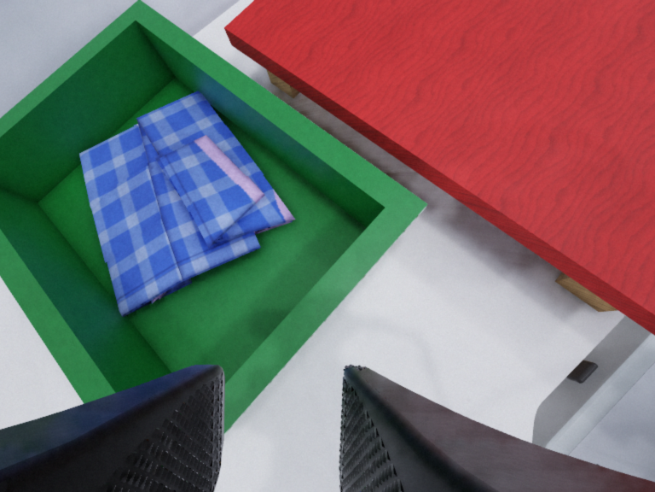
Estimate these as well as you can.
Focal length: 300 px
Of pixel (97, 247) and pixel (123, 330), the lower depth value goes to pixel (123, 330).
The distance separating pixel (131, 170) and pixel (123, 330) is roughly 6.9 in.
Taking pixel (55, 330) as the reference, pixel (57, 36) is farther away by 3.9 in.
